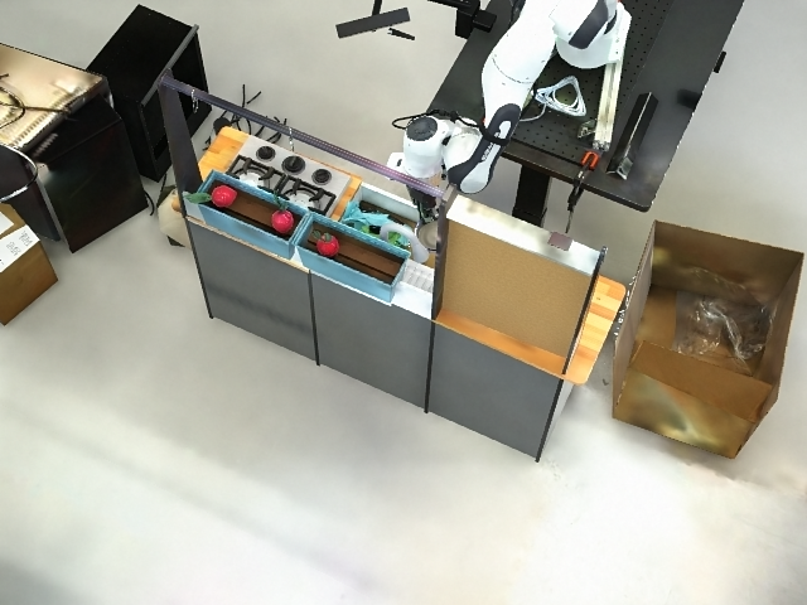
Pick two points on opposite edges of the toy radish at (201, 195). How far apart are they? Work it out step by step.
Actual size ~ 12.4 cm
Edge pixels: (183, 195), (235, 195)
Size in the image = 235 - 183 = 52 px
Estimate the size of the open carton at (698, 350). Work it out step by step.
Actual size ~ 58.1 cm
Edge pixels: (679, 440), (724, 234)
Size in the image = sqrt((724 - 679)**2 + (440 - 234)**2) = 211 px
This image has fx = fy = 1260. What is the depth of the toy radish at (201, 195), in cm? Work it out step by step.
Distance from the camera = focal length * actual size / size in the image = 1260 * 12.4 / 52 = 300.5 cm
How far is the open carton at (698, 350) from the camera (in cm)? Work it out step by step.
Distance from the camera = focal length * actual size / size in the image = 1260 * 58.1 / 211 = 346.9 cm
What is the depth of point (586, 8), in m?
2.58
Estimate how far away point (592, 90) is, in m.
3.17
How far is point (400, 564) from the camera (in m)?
3.33
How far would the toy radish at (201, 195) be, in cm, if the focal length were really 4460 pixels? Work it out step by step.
Distance from the camera = focal length * actual size / size in the image = 4460 * 12.4 / 52 = 1063.5 cm
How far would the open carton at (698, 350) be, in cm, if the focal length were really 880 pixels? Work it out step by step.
Distance from the camera = focal length * actual size / size in the image = 880 * 58.1 / 211 = 242.3 cm
